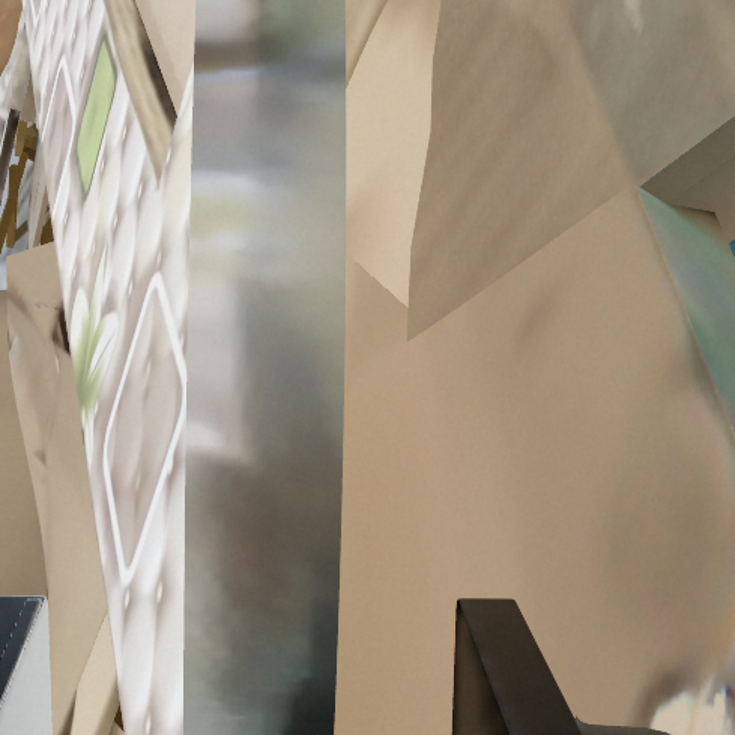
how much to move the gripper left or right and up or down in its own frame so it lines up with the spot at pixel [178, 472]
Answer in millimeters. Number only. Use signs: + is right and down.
-25, 56
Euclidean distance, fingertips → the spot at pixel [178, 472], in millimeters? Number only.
261
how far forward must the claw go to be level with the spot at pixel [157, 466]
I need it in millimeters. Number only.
278
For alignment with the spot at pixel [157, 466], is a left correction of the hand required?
yes
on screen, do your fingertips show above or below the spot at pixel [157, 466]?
below
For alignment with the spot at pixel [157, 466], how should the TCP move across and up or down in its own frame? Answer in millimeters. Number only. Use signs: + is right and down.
-33, 62
